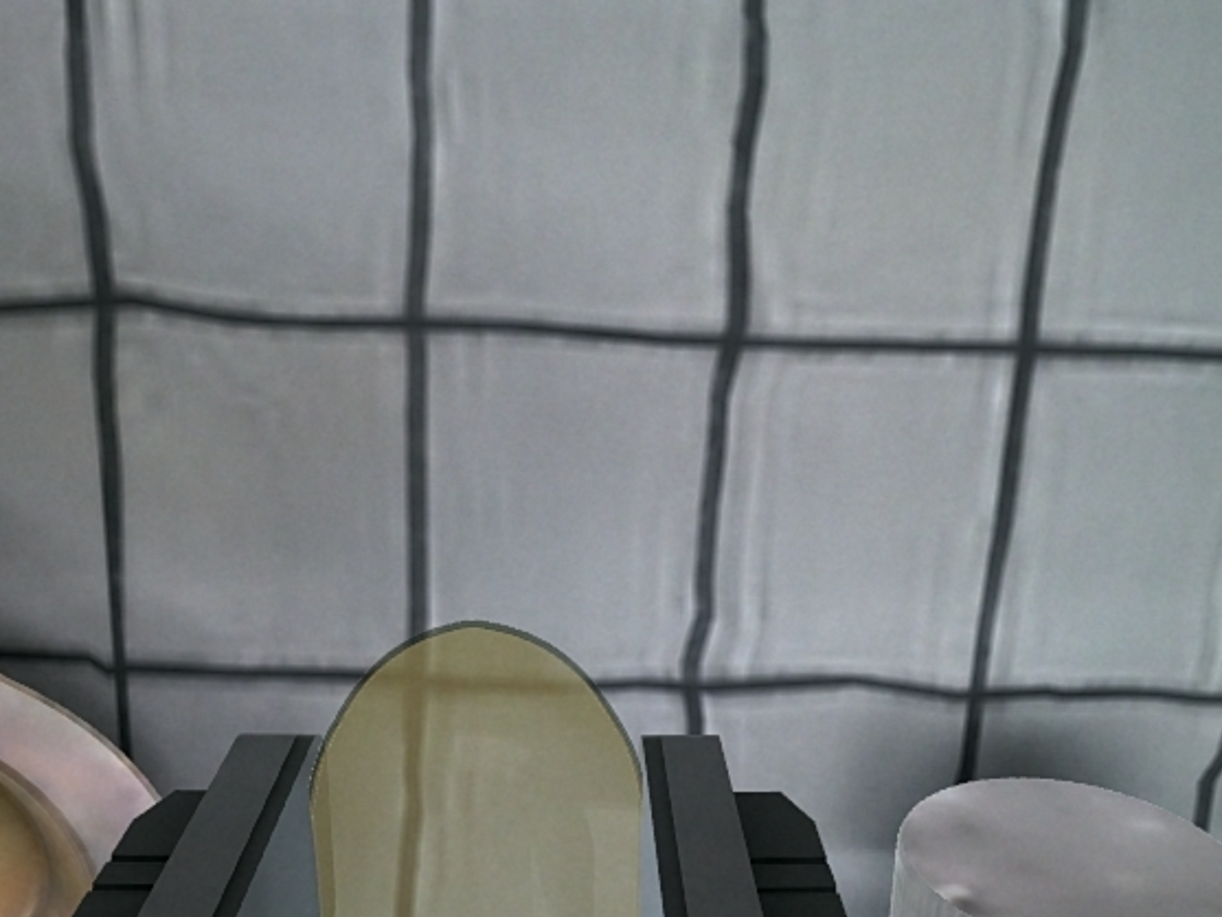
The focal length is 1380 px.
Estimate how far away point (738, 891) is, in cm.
9.4
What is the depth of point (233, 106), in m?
0.158
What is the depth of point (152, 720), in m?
0.184
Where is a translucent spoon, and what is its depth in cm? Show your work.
Position in the image: (518, 823)
Opposite edges: (314, 836), (640, 836)
Apparent size = 640 − 314 = 326 px
True size ≈ 2.8 cm
Distance = focal length × true size / apparent size = 1380 × 2.8 / 326 = 11.9 cm
